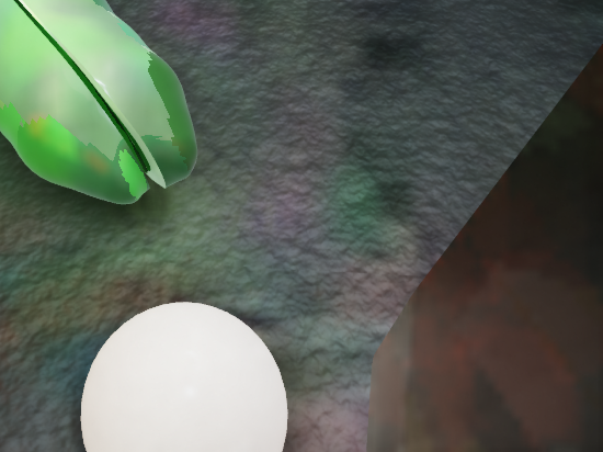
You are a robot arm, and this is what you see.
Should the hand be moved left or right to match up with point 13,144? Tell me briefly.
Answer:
From what I can see, left.
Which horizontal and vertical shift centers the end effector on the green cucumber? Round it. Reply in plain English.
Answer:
0.01m to the left and 0.02m up to line up with the green cucumber.
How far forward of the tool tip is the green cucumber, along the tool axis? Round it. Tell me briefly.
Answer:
The green cucumber is 0.08m ahead.
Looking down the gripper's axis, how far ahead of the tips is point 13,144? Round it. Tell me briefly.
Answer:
Something like 0.09m.
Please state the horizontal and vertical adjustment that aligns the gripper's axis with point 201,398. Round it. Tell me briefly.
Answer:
Shift 0.01m to the right and 0.02m down.
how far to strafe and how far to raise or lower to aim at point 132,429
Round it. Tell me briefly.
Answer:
You'd go 0.00m to the left and 0.03m down.
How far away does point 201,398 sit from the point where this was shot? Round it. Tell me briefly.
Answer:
I'd estimate 0.14m.
